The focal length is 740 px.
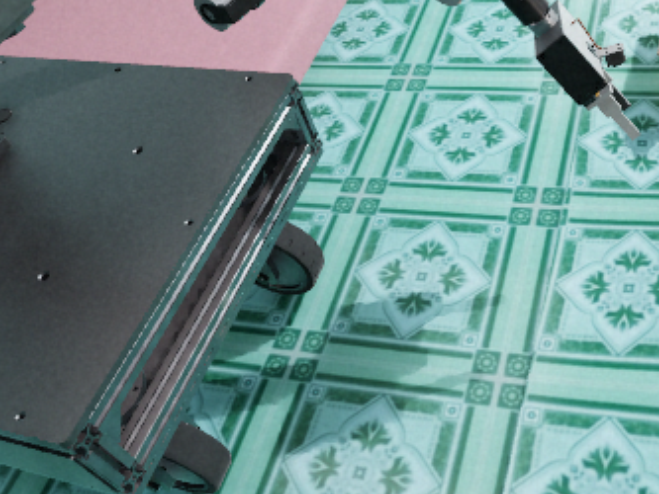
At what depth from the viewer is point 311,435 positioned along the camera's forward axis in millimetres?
1070

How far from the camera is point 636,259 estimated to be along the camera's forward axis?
1.066 metres

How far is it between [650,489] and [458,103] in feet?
2.556

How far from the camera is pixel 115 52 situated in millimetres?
1605

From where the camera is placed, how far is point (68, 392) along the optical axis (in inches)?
29.11

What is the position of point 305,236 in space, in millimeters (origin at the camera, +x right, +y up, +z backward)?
(-32, 18, -1114)

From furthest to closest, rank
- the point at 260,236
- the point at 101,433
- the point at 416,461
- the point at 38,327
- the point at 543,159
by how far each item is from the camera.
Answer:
the point at 543,159 > the point at 416,461 > the point at 260,236 > the point at 38,327 > the point at 101,433

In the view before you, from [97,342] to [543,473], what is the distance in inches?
21.71

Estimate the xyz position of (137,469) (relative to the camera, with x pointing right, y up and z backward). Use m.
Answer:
(-0.188, -0.223, -0.812)

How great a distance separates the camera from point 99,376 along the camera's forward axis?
0.740 meters

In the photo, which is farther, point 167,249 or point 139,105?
point 139,105

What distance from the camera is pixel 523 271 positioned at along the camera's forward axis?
1123 mm

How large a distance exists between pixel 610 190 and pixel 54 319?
0.824 meters

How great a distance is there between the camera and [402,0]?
1640 mm

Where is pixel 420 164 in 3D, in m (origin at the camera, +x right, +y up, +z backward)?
(0.165, 0.148, -1.319)

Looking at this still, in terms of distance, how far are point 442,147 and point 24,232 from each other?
0.712 m

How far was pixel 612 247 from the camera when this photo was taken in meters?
1.091

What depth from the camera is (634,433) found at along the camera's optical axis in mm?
922

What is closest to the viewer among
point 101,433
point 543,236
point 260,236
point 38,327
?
point 101,433

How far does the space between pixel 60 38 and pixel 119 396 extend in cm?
117.5

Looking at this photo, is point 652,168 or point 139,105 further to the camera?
point 652,168

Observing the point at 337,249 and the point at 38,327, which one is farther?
the point at 337,249

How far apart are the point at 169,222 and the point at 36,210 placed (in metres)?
0.178
